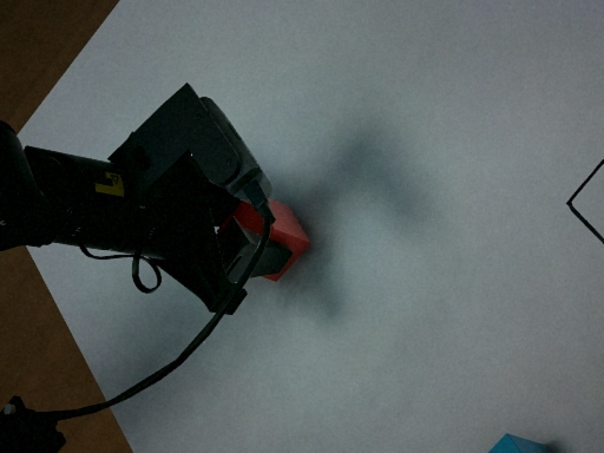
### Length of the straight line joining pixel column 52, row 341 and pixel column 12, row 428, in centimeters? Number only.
124.7

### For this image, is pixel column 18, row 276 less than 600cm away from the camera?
Yes.

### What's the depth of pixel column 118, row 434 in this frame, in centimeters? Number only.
225.7

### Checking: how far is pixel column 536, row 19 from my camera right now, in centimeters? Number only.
99.6

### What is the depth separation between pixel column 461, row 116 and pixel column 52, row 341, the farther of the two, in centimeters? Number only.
139.7

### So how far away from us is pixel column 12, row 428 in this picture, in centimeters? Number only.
117.7

